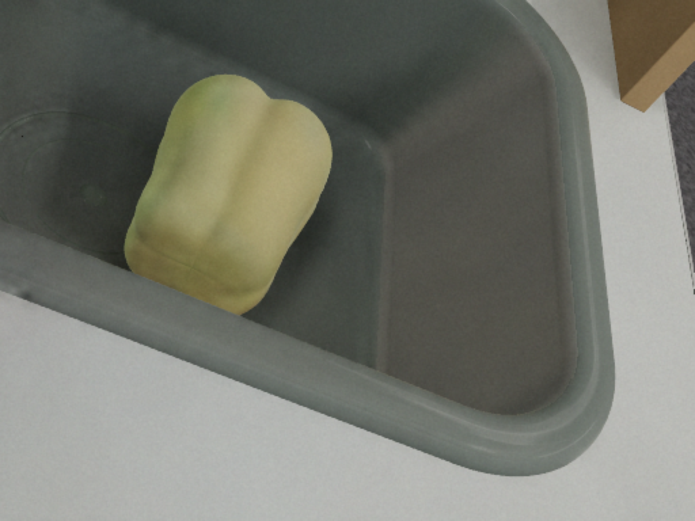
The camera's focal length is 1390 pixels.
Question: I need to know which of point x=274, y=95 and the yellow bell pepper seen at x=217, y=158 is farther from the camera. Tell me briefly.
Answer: Point x=274, y=95 is farther.

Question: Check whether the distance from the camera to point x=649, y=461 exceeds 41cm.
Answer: No

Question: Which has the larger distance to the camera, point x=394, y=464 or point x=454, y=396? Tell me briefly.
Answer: Point x=454, y=396 is the more distant one.

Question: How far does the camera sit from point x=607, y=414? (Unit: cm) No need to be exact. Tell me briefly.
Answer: Maybe 32cm.

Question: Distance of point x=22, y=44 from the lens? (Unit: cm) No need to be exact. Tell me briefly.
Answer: That's 39cm.

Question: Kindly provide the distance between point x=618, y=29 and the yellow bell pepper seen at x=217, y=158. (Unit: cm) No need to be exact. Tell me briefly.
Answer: I'd say 15cm.

